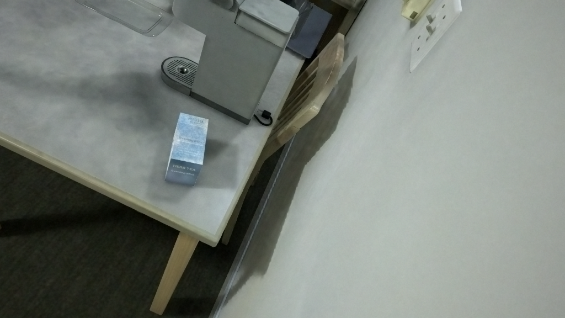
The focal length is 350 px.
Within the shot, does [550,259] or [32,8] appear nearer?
[550,259]

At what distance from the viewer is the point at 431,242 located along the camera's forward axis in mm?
298

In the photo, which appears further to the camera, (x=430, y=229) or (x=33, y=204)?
(x=33, y=204)

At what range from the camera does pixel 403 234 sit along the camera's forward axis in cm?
34.7

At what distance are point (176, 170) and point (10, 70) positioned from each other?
1.426 feet

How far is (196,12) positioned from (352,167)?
0.468m

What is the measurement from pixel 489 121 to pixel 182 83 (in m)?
0.757

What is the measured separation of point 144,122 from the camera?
82.6cm

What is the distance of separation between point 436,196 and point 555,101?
0.120m

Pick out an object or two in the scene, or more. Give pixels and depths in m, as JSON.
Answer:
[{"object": "grey coffee maker", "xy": [239, 73], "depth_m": 0.835}, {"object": "drip tray", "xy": [181, 81], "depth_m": 0.908}]

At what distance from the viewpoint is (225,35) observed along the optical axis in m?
0.775

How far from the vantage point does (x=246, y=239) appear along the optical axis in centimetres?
159.4

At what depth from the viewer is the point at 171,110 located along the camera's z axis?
87.9 centimetres

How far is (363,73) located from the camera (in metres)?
0.988

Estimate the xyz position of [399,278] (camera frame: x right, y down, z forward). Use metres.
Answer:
(0.104, 0.106, 0.315)

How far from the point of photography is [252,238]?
147.1cm

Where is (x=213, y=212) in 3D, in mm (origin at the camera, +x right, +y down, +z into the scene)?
(-146, 115, 755)

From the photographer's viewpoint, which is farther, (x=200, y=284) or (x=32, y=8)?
(x=200, y=284)
